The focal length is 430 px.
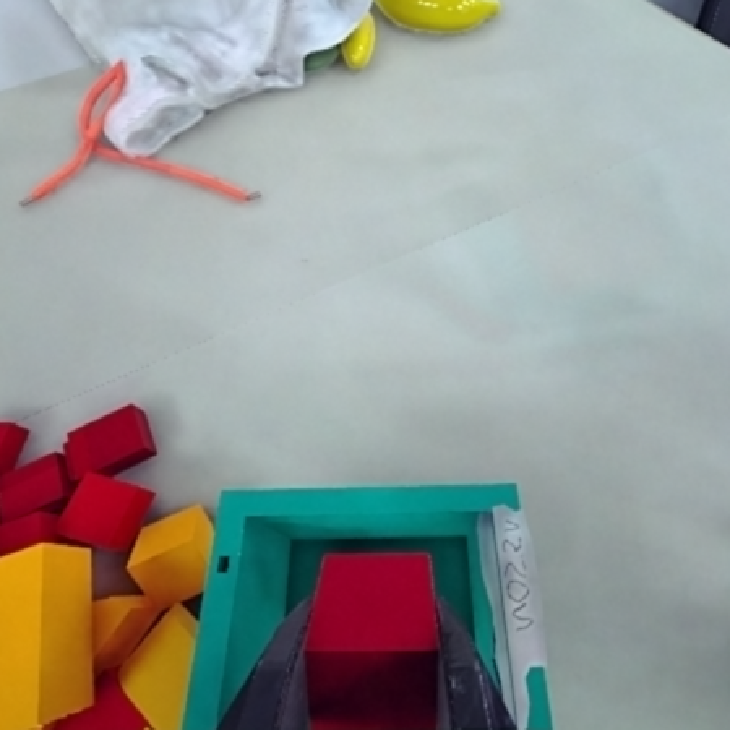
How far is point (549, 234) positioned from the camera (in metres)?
0.33

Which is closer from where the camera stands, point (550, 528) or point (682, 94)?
point (550, 528)

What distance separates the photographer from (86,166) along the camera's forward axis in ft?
1.33

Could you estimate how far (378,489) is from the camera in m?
0.17

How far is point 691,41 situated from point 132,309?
2.011ft

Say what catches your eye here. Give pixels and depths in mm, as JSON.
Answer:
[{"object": "yellow banana", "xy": [419, 10], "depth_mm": 450}, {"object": "large yellow block", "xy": [12, 687], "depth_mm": 172}, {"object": "red block", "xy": [119, 442], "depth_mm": 264}]

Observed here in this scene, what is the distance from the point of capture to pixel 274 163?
15.34 inches

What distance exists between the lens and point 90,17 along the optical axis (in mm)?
404

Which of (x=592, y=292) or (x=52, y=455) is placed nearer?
(x=52, y=455)

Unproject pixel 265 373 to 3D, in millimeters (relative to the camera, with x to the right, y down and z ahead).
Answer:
(-64, 6, 294)

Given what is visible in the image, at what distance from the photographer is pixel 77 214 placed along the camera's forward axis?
0.38 metres

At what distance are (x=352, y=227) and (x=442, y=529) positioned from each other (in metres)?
0.24

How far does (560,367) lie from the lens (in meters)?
0.28

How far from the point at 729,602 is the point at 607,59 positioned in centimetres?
49.7

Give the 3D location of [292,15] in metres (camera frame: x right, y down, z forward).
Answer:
(-0.064, -0.321, 0.398)

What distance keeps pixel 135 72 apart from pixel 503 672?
478 mm

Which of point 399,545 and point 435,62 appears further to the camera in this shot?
point 435,62

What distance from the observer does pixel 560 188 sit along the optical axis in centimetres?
35.0
